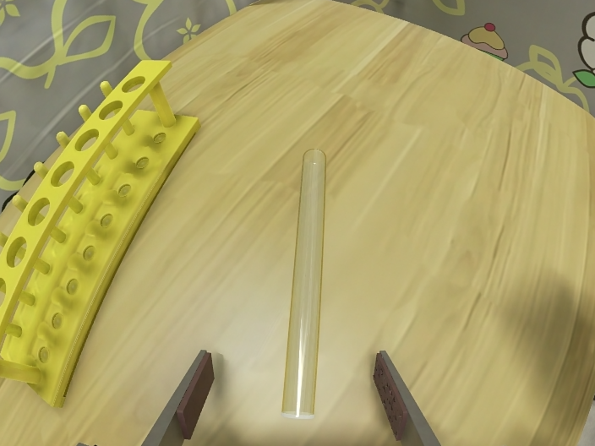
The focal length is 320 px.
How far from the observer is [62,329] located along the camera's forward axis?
0.19 meters

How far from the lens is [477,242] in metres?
0.22

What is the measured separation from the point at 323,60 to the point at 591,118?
396 mm

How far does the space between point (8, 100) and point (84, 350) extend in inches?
11.00

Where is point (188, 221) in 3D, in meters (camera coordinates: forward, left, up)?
(0.244, 0.088, 0.001)

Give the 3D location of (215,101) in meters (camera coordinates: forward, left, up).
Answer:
(0.313, 0.087, 0.129)

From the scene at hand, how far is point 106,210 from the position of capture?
9.38 inches

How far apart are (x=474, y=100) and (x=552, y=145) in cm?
10.8

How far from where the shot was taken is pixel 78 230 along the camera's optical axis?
23.0 centimetres

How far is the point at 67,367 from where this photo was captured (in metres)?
0.18

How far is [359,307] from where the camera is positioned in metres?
0.21

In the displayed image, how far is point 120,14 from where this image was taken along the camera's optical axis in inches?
11.45

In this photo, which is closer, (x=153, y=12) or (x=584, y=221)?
(x=584, y=221)

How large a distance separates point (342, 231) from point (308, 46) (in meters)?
0.26

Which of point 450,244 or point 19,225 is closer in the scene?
point 19,225

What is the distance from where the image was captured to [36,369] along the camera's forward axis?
0.17 metres

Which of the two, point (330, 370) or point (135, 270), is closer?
point (330, 370)
